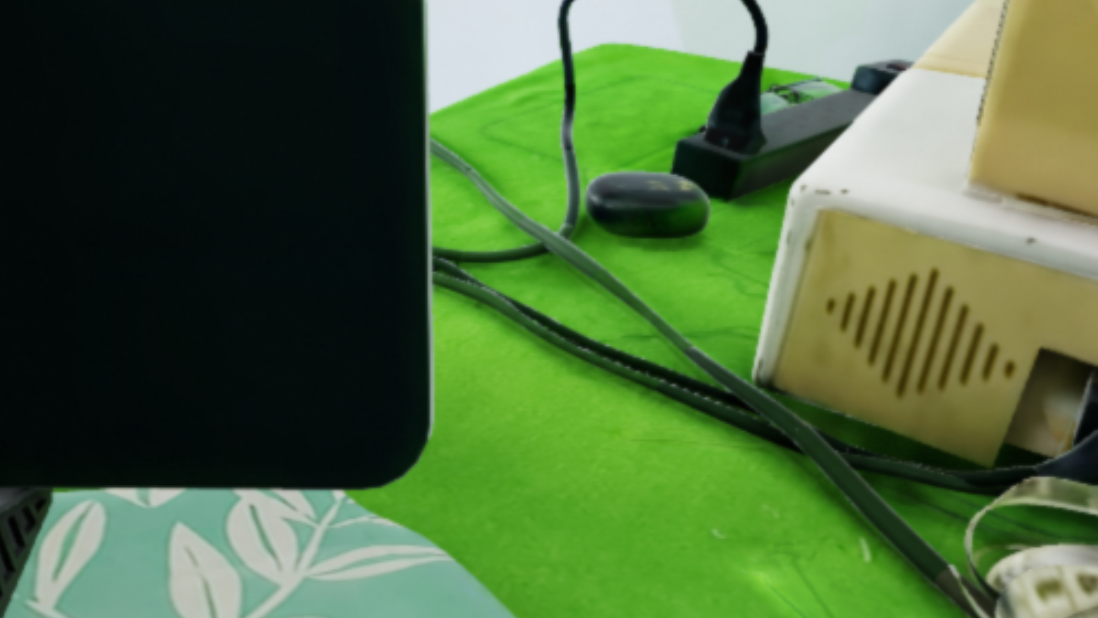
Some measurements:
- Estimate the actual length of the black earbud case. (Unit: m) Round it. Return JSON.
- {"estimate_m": 0.06}
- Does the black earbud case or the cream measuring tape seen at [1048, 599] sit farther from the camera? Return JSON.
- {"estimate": "black earbud case"}
